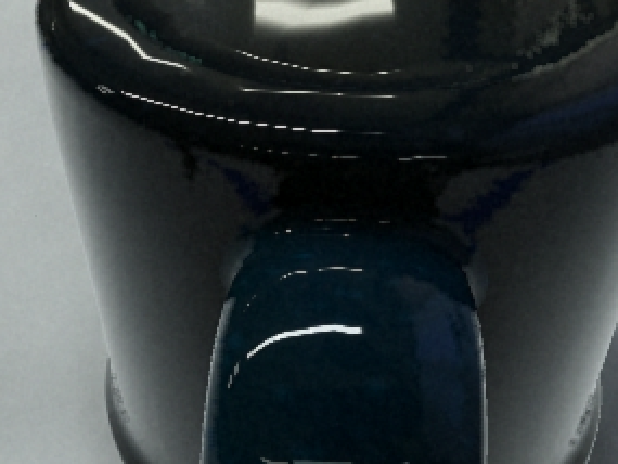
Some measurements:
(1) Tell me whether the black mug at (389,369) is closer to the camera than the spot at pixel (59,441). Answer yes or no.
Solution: Yes
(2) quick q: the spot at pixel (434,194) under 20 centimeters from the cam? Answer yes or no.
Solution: Yes
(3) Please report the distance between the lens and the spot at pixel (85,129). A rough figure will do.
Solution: 9 centimeters
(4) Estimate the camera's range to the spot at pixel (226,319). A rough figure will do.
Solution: 7 centimeters
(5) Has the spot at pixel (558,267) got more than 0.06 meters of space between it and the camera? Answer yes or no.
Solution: Yes
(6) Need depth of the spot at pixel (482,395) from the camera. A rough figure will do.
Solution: 7 centimeters
